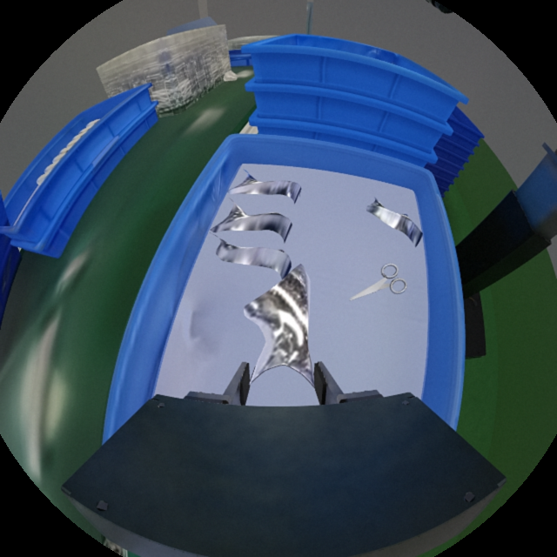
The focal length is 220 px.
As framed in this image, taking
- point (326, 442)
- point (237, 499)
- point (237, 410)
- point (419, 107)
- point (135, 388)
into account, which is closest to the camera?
point (237, 499)

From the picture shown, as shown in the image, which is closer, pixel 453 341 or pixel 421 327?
pixel 453 341

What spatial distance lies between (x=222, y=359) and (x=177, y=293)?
9.9 centimetres

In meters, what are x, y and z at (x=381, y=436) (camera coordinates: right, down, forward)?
(0.044, 0.067, 0.069)

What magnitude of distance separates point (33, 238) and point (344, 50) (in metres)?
1.020

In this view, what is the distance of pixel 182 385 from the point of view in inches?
8.61

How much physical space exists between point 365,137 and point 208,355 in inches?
16.60

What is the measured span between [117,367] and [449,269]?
0.407 metres

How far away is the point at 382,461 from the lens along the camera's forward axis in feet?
0.179

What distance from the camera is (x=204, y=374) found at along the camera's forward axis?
0.225m

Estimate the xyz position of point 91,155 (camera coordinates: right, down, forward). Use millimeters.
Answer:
(-437, -288, 324)

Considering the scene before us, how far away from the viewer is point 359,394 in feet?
0.370

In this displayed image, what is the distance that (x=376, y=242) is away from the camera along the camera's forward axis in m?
0.293

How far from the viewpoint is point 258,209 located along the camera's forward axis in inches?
12.51

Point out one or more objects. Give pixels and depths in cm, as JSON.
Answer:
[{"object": "blue tray", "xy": [444, 270], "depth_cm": 23.9}, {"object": "silver scissors", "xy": [372, 289], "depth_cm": 26.1}]

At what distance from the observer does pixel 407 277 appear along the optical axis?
271 mm

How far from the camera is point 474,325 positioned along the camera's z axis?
2.263ft
